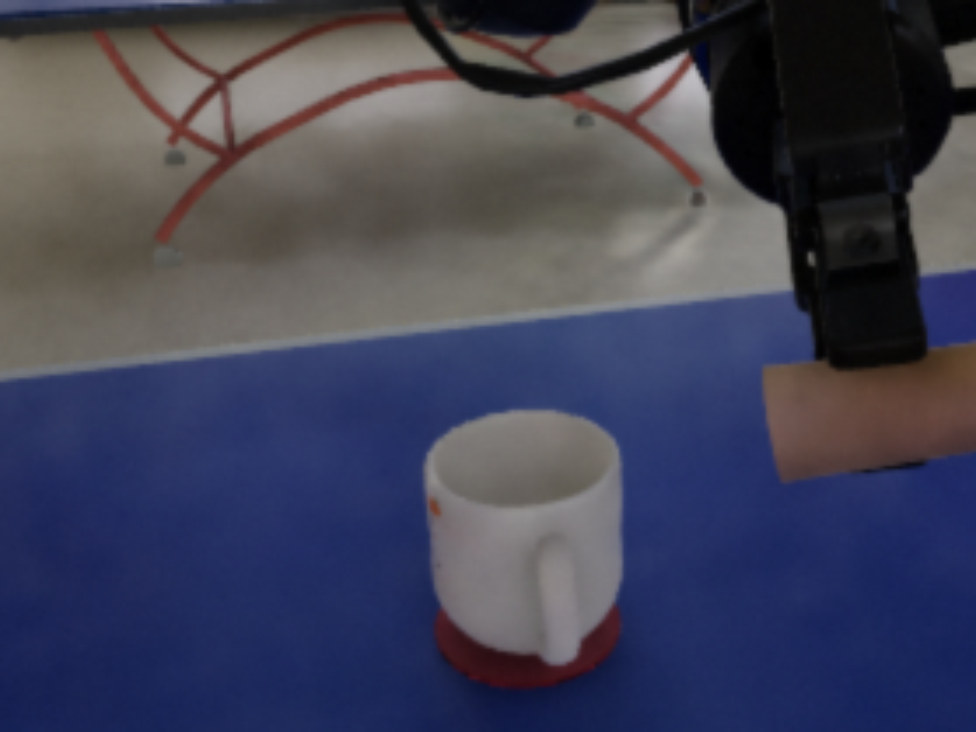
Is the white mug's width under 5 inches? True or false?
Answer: True
